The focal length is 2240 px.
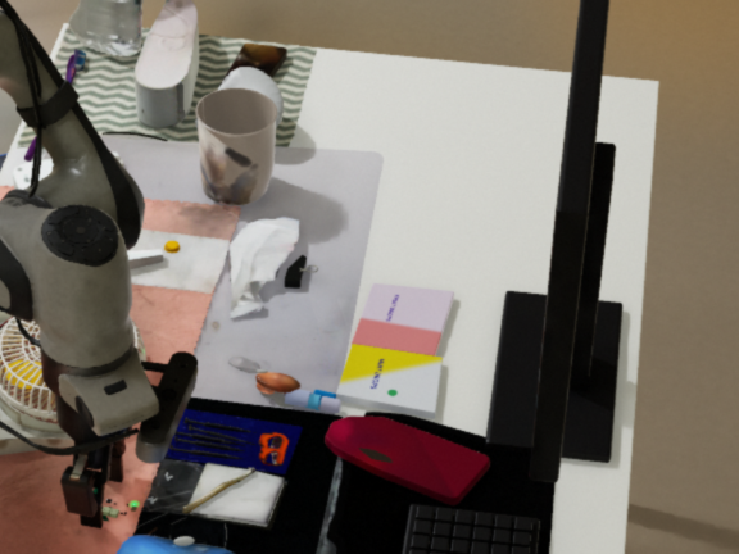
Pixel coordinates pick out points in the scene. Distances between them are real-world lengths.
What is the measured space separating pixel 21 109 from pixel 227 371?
1.383 ft

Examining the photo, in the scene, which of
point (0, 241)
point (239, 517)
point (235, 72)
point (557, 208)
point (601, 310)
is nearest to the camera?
point (557, 208)

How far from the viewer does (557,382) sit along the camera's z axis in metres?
2.011

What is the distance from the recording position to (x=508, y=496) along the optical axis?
2.259 m

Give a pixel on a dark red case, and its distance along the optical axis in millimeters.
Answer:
[400, 448], 2288 millimeters

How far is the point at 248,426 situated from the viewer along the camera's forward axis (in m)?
2.320

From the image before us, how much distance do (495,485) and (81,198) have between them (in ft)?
1.715

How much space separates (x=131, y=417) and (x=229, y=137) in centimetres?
55.1

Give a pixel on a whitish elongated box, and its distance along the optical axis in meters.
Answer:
(169,71), 2.685 meters

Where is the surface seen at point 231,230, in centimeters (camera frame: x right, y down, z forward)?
(-15.8, -5.4, 255.8)

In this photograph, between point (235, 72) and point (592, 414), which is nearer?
point (592, 414)

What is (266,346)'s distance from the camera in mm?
2418

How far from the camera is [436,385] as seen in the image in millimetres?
2365

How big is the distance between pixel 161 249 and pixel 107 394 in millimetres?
477

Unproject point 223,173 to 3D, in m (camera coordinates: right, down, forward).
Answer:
(-0.166, -0.118, 2.553)

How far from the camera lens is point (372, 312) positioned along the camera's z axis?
2.449 m

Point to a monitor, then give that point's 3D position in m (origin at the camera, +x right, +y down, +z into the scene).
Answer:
[545,368], at (0.157, 0.082, 2.002)

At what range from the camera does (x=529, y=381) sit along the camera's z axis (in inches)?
93.33

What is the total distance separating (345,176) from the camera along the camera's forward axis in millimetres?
2640

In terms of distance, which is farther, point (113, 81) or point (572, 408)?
point (113, 81)
